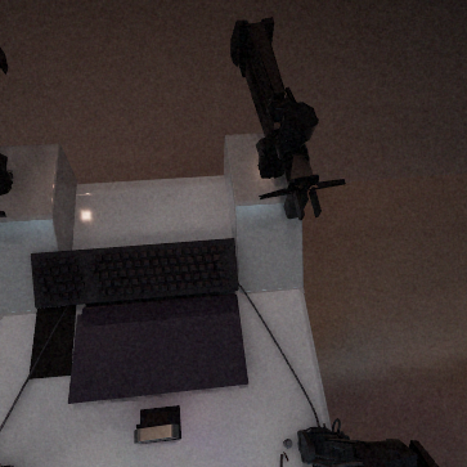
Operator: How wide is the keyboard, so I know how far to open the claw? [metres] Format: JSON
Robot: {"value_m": 0.123}
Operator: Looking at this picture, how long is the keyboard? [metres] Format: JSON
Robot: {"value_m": 0.434}
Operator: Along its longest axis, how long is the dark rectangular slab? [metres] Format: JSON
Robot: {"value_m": 0.356}
